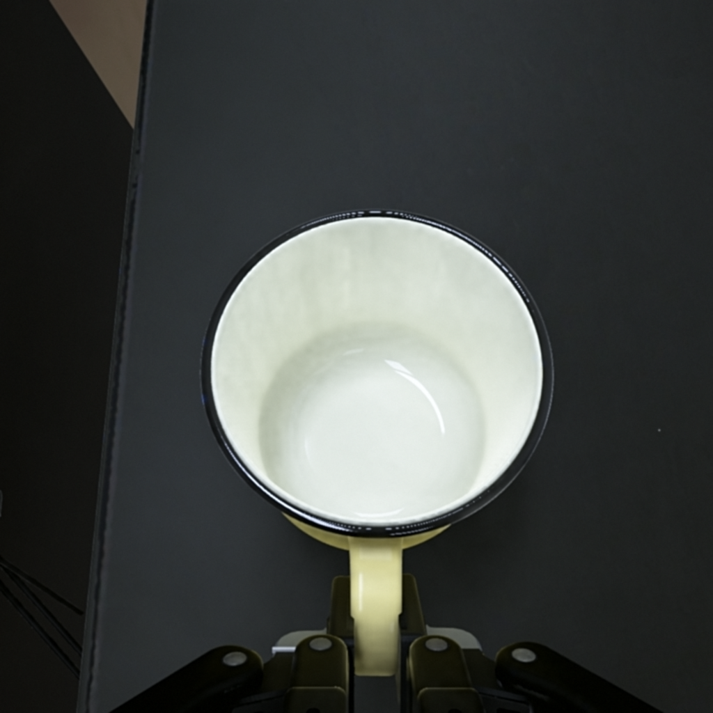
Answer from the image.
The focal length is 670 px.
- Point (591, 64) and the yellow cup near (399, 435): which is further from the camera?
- Point (591, 64)
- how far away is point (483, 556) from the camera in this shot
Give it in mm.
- 267 mm
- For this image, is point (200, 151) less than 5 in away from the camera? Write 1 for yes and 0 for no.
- 0
